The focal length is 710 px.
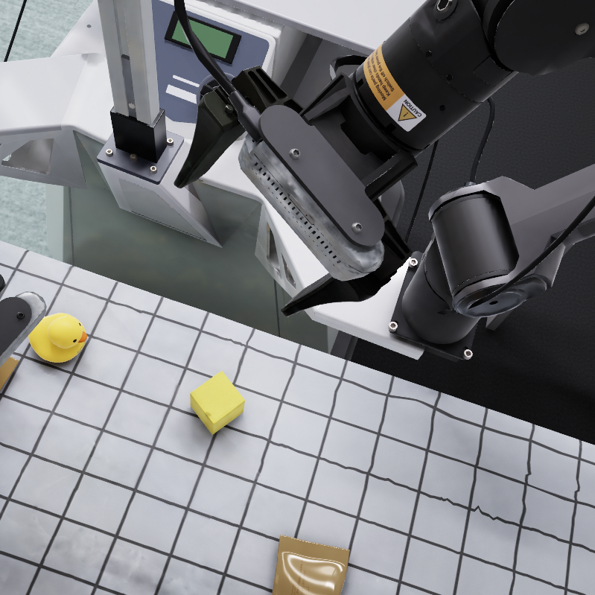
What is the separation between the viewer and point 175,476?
62.7 centimetres

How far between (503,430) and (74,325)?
0.411m

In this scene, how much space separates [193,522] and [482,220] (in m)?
0.347

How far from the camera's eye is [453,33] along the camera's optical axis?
32.6cm

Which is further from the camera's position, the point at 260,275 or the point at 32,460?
the point at 260,275

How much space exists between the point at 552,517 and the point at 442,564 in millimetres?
114

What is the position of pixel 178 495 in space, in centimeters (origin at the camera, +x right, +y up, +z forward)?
(-10.2, -17.0, 62.0)

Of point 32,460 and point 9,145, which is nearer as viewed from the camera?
point 32,460

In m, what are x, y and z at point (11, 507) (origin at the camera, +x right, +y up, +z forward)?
(-0.237, -0.174, 0.598)

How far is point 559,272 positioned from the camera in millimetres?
1707

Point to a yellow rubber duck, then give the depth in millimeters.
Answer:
(45, 340), 643 millimeters

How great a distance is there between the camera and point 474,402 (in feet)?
5.022

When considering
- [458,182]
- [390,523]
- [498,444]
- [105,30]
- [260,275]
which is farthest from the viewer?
[458,182]

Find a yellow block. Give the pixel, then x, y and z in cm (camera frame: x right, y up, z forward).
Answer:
(225, 403), at (-6.3, -9.2, 62.5)

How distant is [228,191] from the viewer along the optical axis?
0.825 meters

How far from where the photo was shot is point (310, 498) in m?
0.633

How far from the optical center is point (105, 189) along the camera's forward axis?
958 millimetres

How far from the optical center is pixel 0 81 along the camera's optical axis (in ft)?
2.650

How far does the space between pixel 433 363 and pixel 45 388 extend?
3.461 feet
